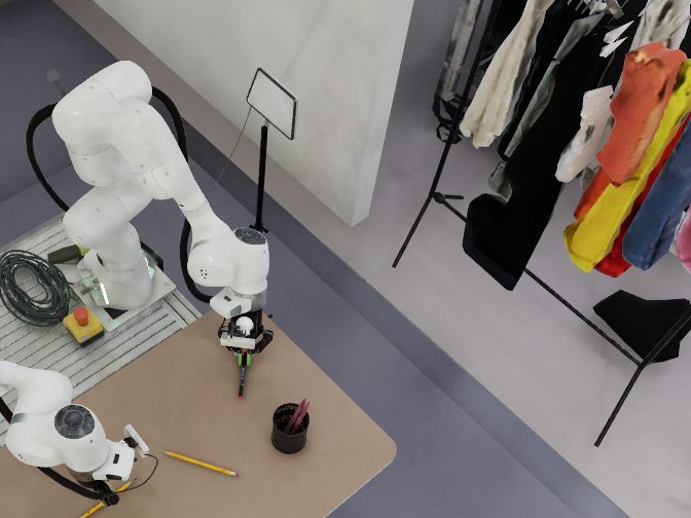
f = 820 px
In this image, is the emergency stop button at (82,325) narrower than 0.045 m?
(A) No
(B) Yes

(A) No

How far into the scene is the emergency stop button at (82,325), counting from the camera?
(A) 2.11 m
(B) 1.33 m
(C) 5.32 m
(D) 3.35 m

(A) 2.11 m

